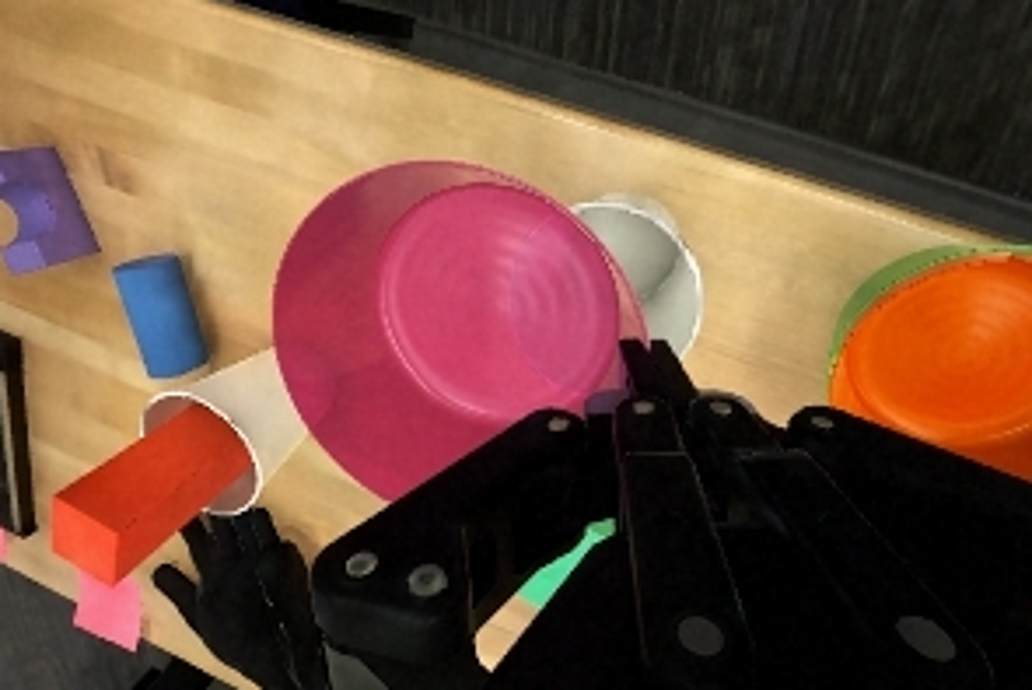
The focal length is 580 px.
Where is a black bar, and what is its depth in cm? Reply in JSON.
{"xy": [1, 495], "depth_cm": 52.8}
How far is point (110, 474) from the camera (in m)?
0.270
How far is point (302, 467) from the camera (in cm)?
42.6
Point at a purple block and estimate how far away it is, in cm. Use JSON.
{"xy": [40, 183], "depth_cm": 37.9}
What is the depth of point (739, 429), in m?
0.112
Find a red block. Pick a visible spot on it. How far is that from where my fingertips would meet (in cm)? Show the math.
Where the fingertips would meet: pixel (642, 368), depth ~ 16.6 cm
Red block: pixel (155, 499), depth ~ 26.7 cm
Ahead = object depth - fingertip depth = 26.7 - 16.6 = 10.1 cm
Right of the fingertips ~ -20.3 cm
Down from the fingertips ~ 7.5 cm
Straight-line distance = sqrt(ahead**2 + right**2 + down**2) = sqrt(10.1**2 + (-20.3)**2 + 7.5**2) = 23.9 cm
